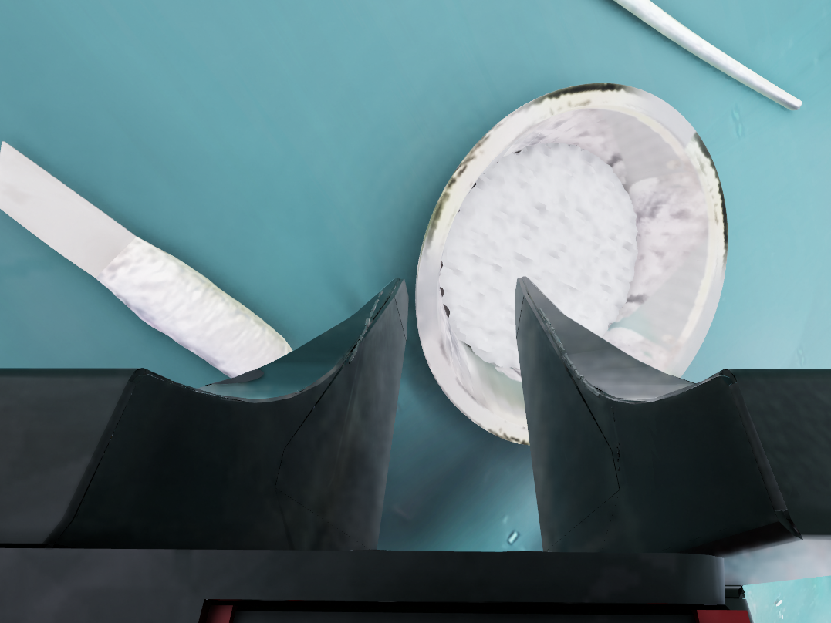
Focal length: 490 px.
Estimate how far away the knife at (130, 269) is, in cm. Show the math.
True span ≈ 1.9 cm
Edge pixels: (114, 294), (148, 243)
Span in pixels = √((148 − 114)² + (294 − 243)²) = 61 px
Distance = focal length × true span ÷ span in pixels = 490 × 1.9 ÷ 61 = 15.3 cm
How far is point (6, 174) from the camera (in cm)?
13.6
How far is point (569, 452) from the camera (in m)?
0.083
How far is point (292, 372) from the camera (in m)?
0.079
